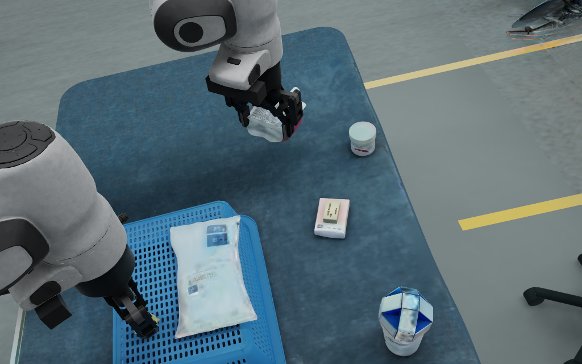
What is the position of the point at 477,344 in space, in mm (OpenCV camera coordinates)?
(541, 470, 1542)

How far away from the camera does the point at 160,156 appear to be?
1141 millimetres

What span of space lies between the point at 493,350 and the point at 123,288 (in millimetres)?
1246

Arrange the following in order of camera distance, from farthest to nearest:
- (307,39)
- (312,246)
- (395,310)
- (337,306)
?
(307,39) > (312,246) > (337,306) > (395,310)

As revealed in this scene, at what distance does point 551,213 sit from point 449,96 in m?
0.66

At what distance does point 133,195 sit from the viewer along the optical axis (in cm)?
107.7

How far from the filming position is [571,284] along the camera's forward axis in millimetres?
1623

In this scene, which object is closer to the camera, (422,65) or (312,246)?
(312,246)

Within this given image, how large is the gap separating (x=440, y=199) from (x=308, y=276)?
1102mm

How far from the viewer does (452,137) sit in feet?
6.78

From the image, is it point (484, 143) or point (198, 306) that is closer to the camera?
point (198, 306)

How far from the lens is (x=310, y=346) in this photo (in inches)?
32.63

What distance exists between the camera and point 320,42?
1329mm

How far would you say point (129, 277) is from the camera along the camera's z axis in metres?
0.62

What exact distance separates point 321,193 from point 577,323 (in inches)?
39.81

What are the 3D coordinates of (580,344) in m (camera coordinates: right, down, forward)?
(0.817, 0.461, 1.505)

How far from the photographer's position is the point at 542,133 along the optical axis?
2.02 m
